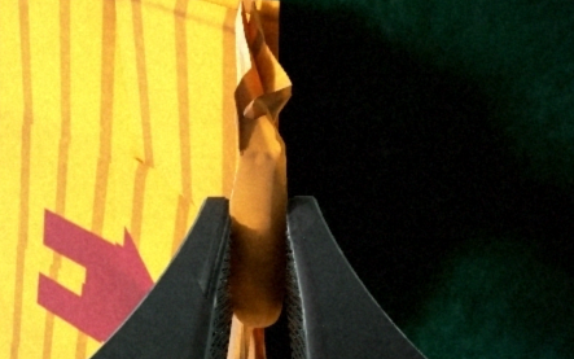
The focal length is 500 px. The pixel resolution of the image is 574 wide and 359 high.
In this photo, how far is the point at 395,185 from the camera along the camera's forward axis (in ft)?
0.652

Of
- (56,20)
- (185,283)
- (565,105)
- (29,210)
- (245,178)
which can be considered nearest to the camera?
(185,283)

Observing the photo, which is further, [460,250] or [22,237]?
[22,237]

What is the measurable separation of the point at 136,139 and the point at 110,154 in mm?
20

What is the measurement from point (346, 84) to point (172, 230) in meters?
0.106

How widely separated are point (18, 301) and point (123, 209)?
125 mm

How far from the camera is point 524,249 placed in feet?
0.618

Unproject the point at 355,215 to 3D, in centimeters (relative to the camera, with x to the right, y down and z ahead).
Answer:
(2.8, 1.5, 20.9)

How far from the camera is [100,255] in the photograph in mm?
269

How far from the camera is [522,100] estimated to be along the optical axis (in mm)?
172

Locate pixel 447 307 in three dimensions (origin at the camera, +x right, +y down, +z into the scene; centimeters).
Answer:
(6.4, 5.1, 20.7)

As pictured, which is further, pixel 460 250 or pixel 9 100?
pixel 9 100

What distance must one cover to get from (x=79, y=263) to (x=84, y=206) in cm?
3.8

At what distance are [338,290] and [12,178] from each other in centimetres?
25.3

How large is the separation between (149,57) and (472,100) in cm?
12.4

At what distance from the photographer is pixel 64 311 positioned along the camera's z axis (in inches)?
11.71

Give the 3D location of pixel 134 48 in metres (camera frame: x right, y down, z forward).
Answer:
(-0.064, -0.054, 0.205)

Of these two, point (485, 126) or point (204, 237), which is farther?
point (485, 126)

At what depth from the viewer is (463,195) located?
0.190 meters

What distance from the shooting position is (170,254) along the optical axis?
0.243 m

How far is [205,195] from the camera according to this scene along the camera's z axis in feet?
0.696

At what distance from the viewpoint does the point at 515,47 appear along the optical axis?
0.167 meters

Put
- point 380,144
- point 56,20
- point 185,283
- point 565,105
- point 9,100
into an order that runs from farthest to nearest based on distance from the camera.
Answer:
point 9,100 > point 56,20 > point 380,144 > point 565,105 > point 185,283
